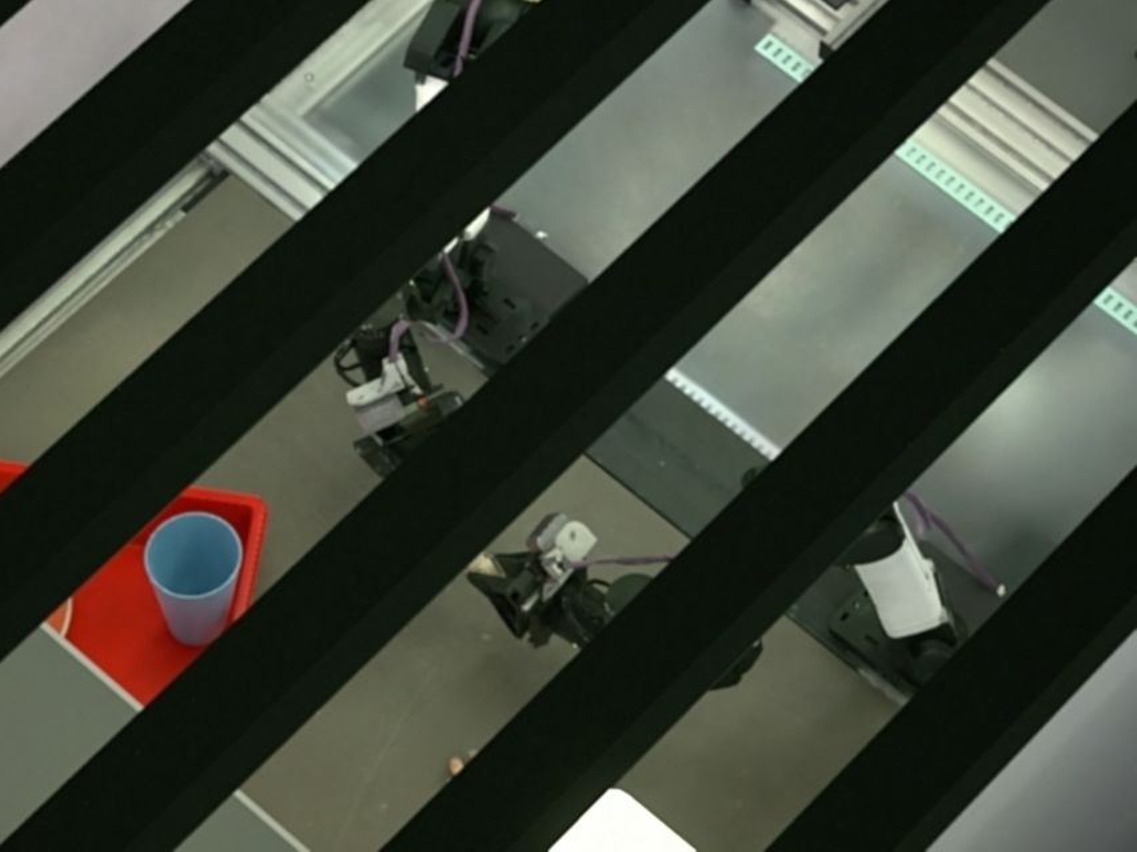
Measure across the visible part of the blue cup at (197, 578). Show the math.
Actual span ≈ 8.4 cm
Opposite edges: (145, 566), (233, 587)
Apparent span = √((233 - 145)² + (587 - 566)²) = 90 px
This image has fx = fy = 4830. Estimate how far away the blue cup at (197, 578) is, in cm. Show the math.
Distance from the camera = focal length · actual span / apparent span = 4830 · 8.4 / 90 = 450.8 cm
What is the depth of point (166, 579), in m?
4.55
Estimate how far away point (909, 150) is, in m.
4.85
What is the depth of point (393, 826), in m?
4.49
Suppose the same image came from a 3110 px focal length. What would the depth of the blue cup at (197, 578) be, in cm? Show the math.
Distance from the camera = focal length · actual span / apparent span = 3110 · 8.4 / 90 = 290.3 cm
